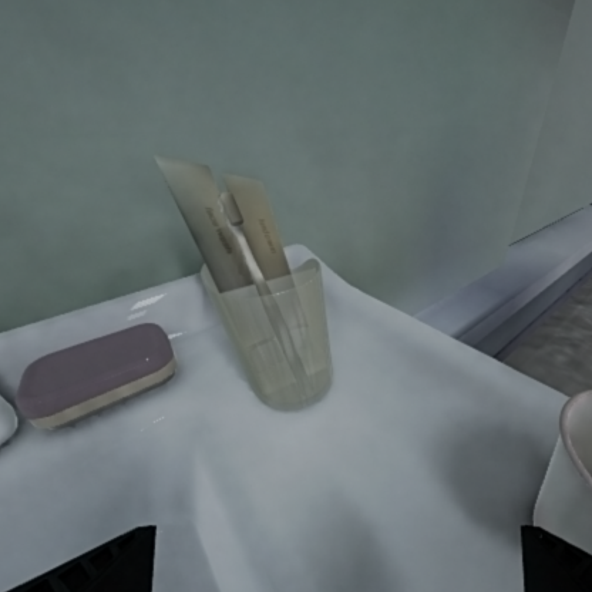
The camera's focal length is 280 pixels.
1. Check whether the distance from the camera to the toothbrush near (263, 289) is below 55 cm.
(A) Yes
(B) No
A
